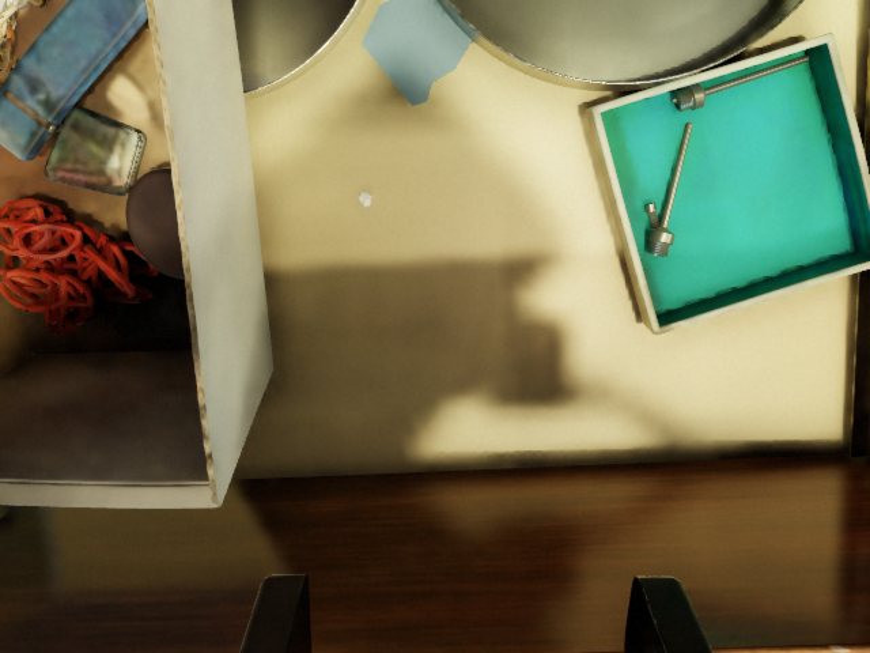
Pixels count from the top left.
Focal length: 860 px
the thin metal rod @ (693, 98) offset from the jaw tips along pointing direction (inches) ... 6.0
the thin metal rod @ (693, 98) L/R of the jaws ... right
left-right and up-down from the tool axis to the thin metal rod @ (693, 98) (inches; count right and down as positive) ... (2.9, -2.7)
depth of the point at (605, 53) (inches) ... 10.3
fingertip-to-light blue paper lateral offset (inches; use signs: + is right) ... -0.5
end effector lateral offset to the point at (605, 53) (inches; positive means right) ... 1.9
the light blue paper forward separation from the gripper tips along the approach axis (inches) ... 6.4
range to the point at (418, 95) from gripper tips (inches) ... 6.9
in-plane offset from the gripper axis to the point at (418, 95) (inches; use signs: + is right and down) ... (-0.4, -2.8)
